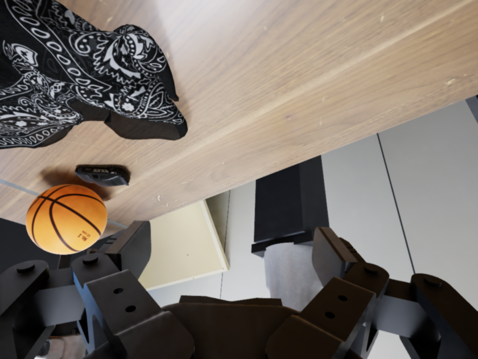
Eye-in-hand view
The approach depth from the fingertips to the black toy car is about 278mm.
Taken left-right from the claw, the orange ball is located 250mm left.
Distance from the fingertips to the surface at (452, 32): 248mm.
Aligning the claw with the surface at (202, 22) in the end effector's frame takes 26mm left and 139mm up.
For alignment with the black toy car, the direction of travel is left.
